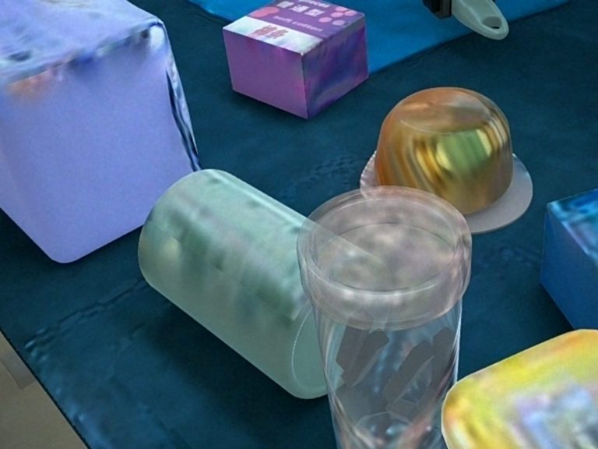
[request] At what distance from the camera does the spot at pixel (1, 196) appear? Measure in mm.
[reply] approx. 435 millimeters
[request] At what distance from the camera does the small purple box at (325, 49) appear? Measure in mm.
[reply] approx. 497 millimeters
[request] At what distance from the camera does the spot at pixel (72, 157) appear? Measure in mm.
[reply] approx. 390 millimeters
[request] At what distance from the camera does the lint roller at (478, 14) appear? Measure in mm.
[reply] approx. 538 millimeters
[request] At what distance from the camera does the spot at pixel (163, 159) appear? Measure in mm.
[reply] approx. 425 millimeters
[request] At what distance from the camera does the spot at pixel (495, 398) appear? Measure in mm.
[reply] approx. 260 millimeters
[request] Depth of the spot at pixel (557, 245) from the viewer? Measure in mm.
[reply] approx. 347 millimeters
